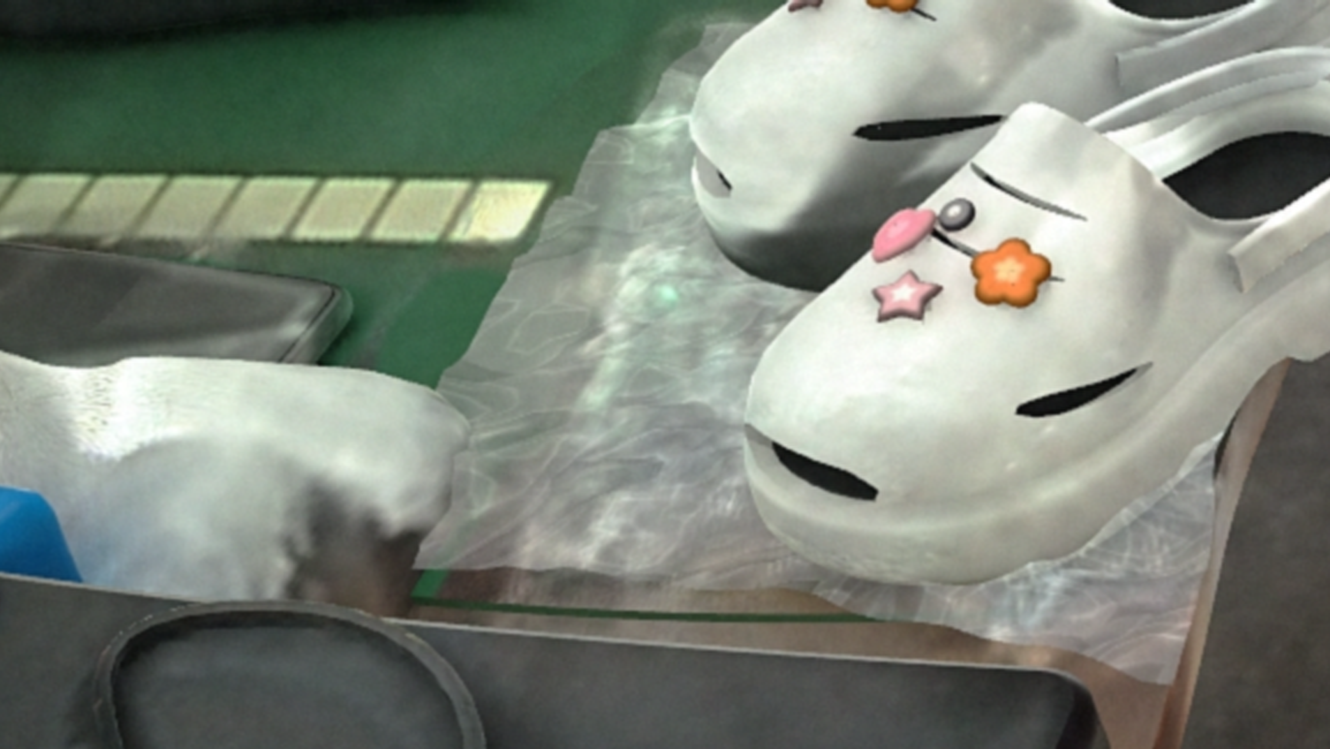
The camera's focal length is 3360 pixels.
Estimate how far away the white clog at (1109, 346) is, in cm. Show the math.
Physical size ≈ 11.4 cm
Edges: (968, 163), (1191, 451)
Size in the image = sqrt((1191 - 968)^2 + (451 - 163)^2) = 364 px
Distance from the camera = focal length * physical size / size in the image = 3360 * 11.4 / 364 = 105.2 cm
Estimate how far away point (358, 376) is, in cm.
110.8
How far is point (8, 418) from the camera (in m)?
1.066
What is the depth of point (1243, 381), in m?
1.068
